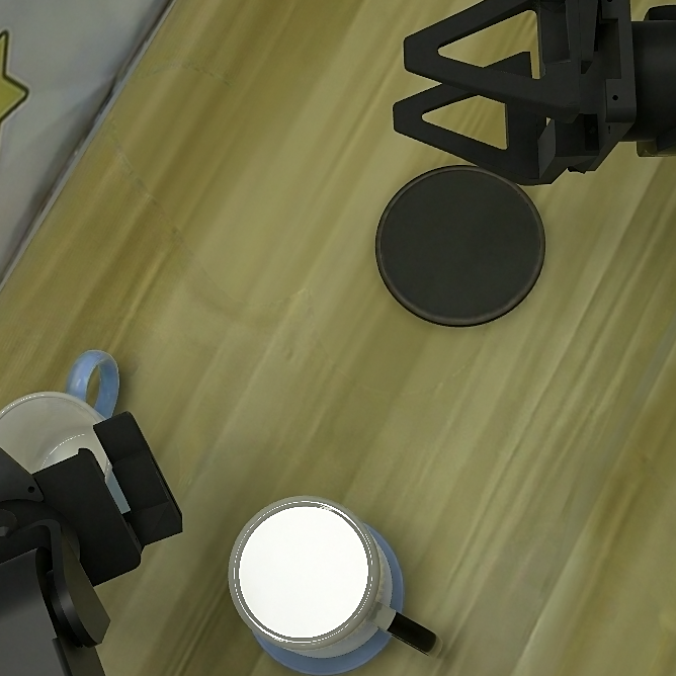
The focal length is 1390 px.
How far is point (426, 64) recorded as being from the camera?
0.608 metres

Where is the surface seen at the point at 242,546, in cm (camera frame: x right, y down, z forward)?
(-5.3, 11.6, 76.8)

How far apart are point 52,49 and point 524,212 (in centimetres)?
32.3

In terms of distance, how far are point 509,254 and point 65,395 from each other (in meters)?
0.295

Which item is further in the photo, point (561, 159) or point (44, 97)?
point (44, 97)

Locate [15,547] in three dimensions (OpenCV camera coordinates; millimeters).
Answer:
(-144, 94, 620)

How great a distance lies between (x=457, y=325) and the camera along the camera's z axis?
88.3 cm

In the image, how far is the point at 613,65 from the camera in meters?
0.627

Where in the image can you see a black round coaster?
(480, 261)

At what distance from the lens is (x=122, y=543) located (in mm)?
681

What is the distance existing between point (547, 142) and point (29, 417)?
35.7cm

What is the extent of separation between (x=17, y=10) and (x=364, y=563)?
0.397m

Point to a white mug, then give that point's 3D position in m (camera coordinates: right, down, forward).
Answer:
[322,595], at (-0.009, 0.141, 0.758)

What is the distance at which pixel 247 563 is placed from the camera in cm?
76.7

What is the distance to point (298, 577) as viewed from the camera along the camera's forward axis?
762mm

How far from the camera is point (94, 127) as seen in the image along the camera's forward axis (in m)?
0.971

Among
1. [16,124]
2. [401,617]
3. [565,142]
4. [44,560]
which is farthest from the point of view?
[16,124]

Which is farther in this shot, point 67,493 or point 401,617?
point 401,617

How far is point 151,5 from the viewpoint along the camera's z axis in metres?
0.960
